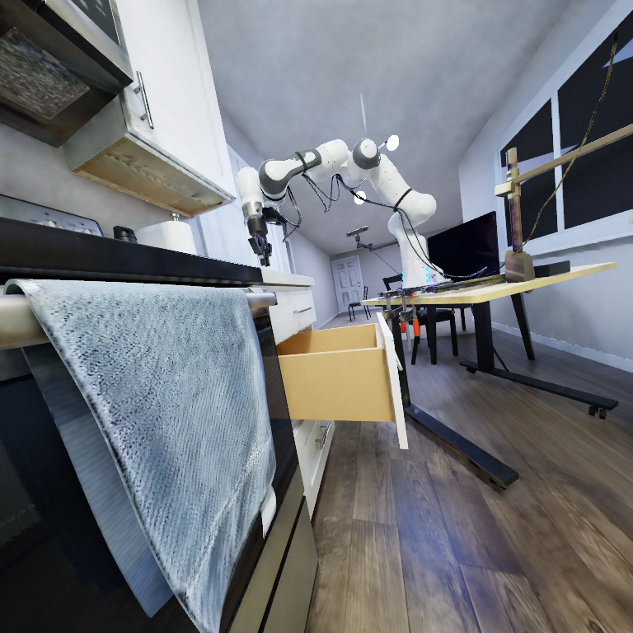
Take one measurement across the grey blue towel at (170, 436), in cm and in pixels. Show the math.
Physical size ≈ 32.2 cm
Endpoints: (121, 282), (223, 604)
Size in pixels = √((223 - 121)² + (604 - 282)²) = 338 px
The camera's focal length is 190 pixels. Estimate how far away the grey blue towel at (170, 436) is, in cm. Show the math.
Depth = focal length · physical size / size in pixels = 190 · 32.2 / 338 = 18.1 cm
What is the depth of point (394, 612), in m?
0.472
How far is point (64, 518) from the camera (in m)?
0.156
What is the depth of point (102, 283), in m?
0.149
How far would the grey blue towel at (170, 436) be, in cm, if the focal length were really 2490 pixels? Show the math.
Depth = focal length · physical size / size in pixels = 2490 · 32.2 / 338 = 237.2 cm
